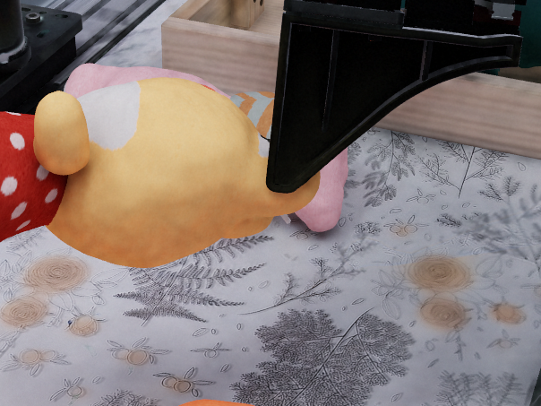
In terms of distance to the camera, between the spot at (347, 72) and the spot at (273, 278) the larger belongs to the spot at (273, 278).
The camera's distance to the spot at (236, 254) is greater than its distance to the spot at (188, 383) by 4 inches.
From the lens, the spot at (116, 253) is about 22 inches away.
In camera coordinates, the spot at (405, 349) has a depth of 28 inches.
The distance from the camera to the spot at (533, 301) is 30 inches.
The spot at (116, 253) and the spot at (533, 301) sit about 12 inches from each other.
